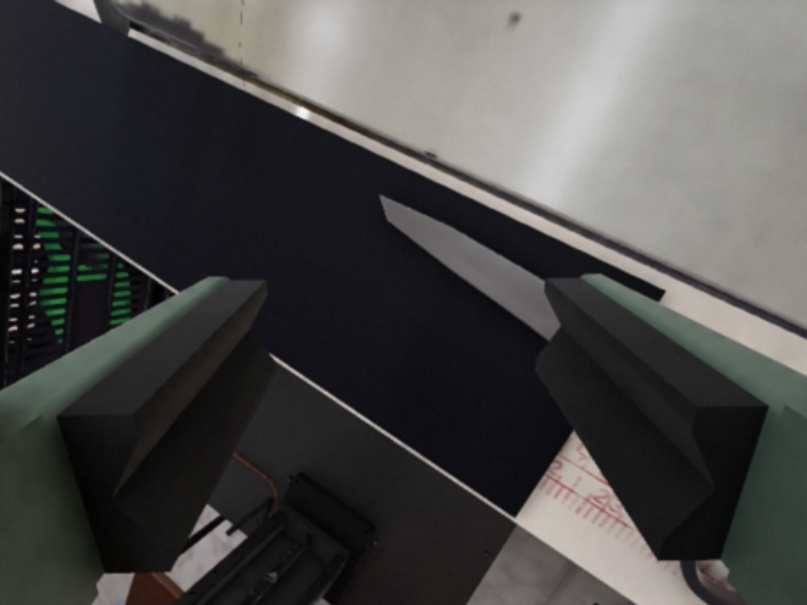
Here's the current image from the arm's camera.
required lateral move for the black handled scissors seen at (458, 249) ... Right
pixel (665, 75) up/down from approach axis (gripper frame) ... 5.8 cm up
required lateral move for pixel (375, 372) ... Left
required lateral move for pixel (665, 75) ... Right
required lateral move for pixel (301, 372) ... Left
